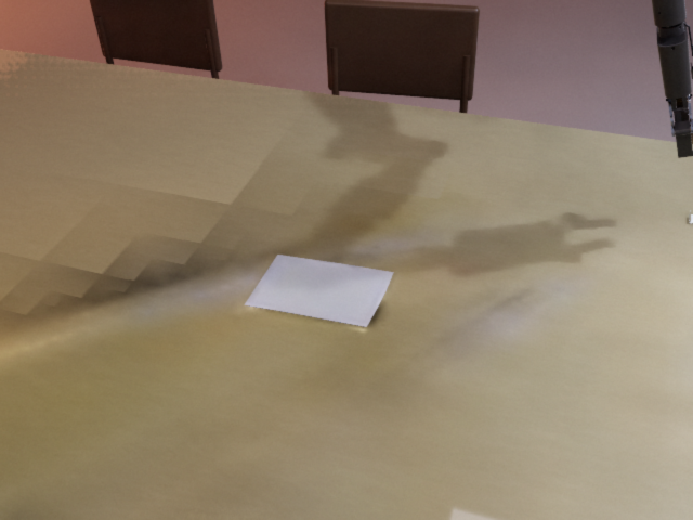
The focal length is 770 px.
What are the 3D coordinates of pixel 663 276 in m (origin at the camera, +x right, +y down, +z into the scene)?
(0.535, 0.028, 1.306)

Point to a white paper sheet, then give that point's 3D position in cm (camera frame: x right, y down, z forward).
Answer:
[302, 294], at (-7.3, 5.7, 129.4)

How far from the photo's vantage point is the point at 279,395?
1128mm

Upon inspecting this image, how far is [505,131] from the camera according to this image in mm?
1689

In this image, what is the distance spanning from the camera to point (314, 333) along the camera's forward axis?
1226mm

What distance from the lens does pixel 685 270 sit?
131.7cm

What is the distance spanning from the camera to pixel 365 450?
105.0 centimetres

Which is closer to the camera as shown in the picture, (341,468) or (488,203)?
(341,468)

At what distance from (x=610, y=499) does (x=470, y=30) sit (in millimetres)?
1412

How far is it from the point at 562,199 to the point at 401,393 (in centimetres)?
58.3

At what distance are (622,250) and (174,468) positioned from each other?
0.840m

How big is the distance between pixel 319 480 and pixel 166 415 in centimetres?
25.0

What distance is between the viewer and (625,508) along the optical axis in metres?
0.970

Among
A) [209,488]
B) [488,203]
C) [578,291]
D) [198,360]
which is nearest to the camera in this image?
[209,488]

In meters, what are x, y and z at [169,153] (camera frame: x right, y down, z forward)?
(-0.380, -0.229, 1.660)

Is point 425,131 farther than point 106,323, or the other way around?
point 425,131

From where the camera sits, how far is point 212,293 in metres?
1.307

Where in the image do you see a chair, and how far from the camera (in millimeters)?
(417, 46), 2115 millimeters

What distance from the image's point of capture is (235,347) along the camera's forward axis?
1207 mm
